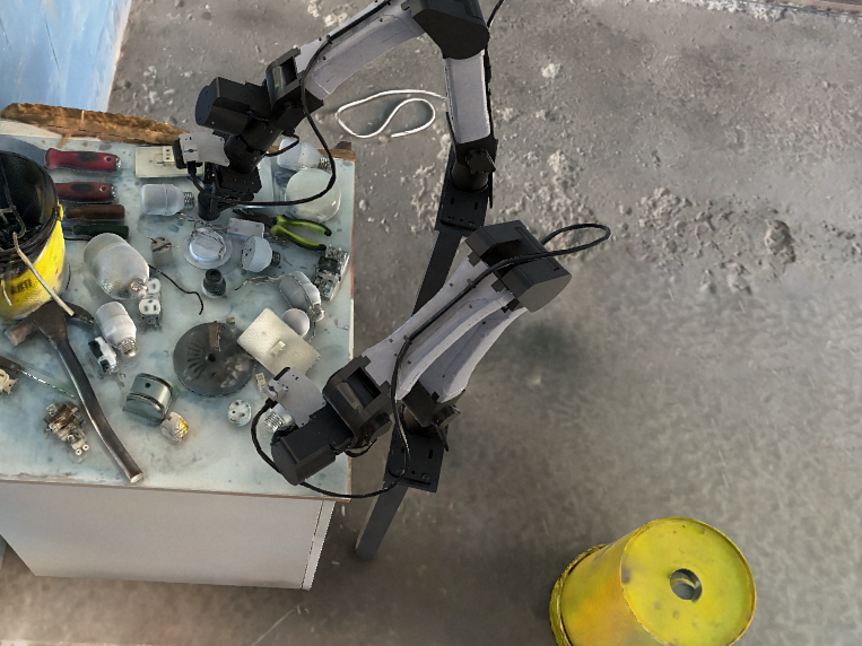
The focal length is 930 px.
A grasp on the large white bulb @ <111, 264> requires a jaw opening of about 0.08 meters.
